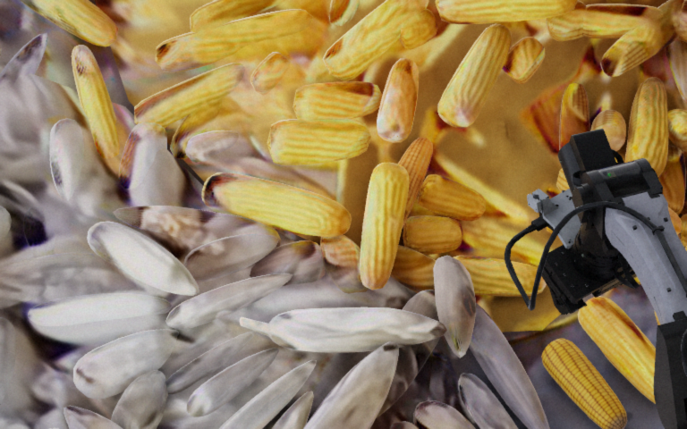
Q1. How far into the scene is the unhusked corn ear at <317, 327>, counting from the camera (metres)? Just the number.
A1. 2.53

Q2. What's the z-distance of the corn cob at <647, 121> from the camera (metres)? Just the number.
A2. 2.71

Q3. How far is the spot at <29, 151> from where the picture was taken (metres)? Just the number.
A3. 2.82

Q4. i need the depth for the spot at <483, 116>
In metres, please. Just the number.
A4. 2.77

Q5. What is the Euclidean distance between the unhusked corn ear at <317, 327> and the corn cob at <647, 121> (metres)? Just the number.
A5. 0.53

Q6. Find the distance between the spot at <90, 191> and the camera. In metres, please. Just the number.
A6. 2.74

